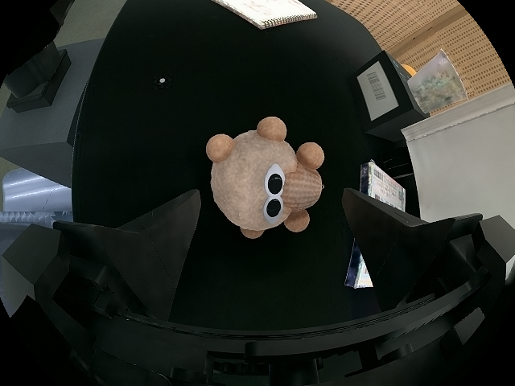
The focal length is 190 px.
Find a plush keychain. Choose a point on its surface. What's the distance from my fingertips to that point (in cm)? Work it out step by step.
Where the fingertips would meet: pixel (273, 197), depth ~ 11.1 cm
Plush keychain: pixel (258, 194), depth ~ 10.8 cm
Ahead = object depth - fingertip depth = 10.8 - 11.1 = -0.3 cm
Right of the fingertips ~ -0.9 cm
Down from the fingertips ~ -0.2 cm
Distance = sqrt(ahead**2 + right**2 + down**2) = sqrt((-0.3)**2 + (-0.9)**2 + (-0.2)**2) = 1.0 cm
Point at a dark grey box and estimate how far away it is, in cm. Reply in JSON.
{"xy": [389, 97], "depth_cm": 18.9}
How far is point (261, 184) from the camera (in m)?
0.107
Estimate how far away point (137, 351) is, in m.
0.030
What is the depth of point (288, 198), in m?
0.111
